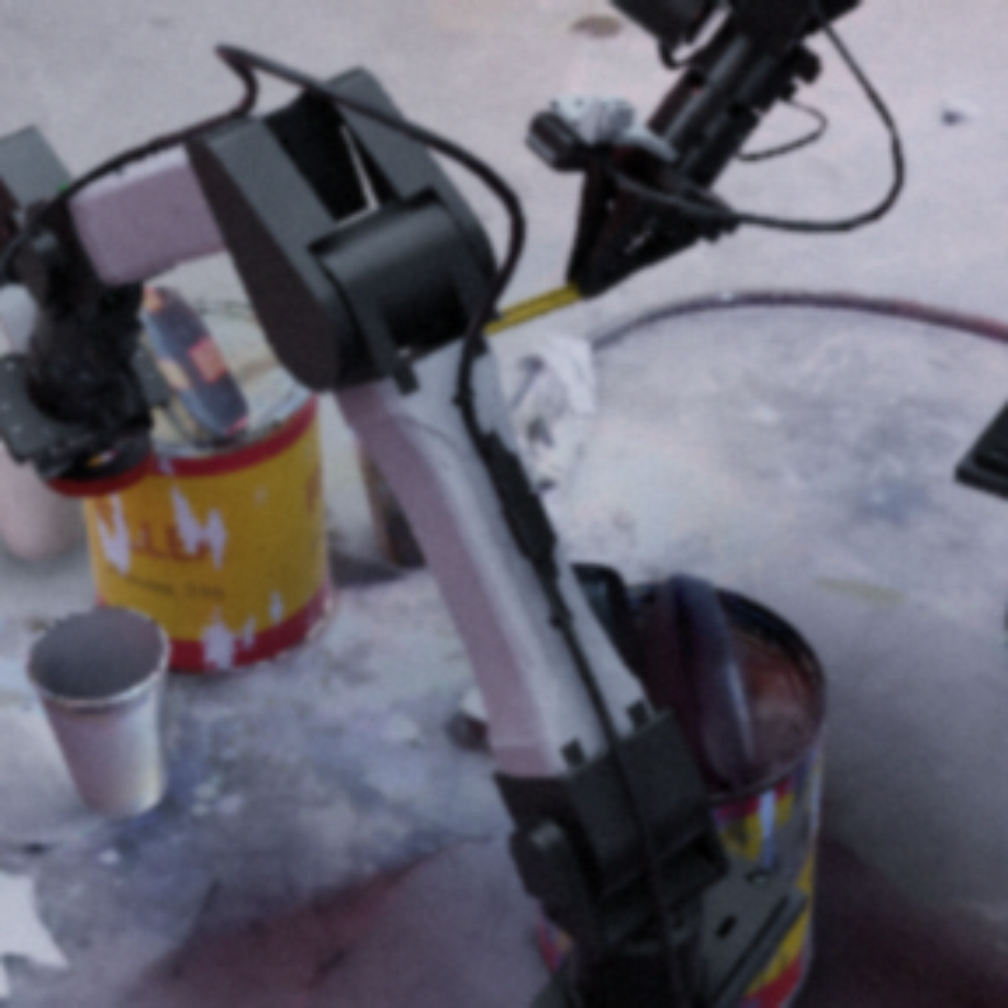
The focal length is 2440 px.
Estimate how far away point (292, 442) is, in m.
1.58
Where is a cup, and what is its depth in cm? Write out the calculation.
Pixel: (124, 712)
Endpoints: (94, 811), (99, 606)
Size in pixels = √((99 - 94)² + (811 - 606)²) = 205 px
Physical size ≈ 13.4 cm
Depth = focal length × physical size / size in pixels = 2440 × 13.4 / 205 = 159.5 cm
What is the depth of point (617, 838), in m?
1.09
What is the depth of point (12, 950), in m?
1.49
